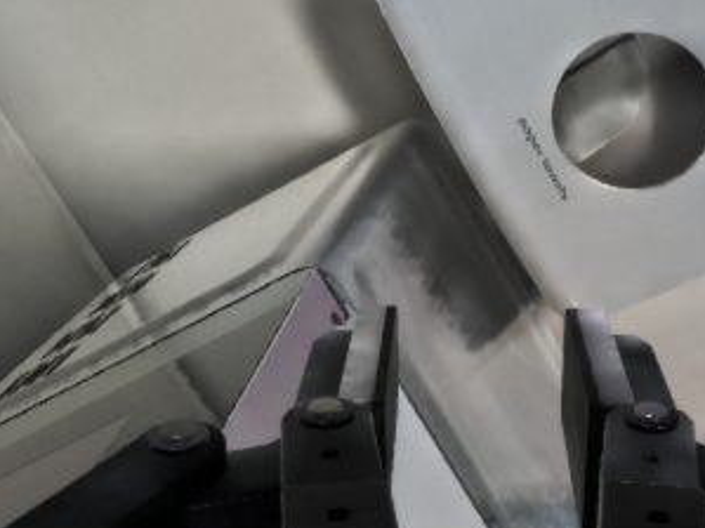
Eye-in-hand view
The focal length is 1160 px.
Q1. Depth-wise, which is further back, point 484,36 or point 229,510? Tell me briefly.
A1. Looking at point 484,36 and point 229,510, the one further back is point 484,36.

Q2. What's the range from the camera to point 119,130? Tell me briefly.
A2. Measured from the camera, point 119,130 is 75.6 cm away.

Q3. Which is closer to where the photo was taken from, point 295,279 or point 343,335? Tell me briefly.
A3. Point 295,279 and point 343,335 differ in depth, and the closer of them is point 343,335.

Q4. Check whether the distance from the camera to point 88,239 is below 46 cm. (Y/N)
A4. N.

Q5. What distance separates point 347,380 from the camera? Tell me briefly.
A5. Looking through the camera, point 347,380 is about 16.8 cm away.

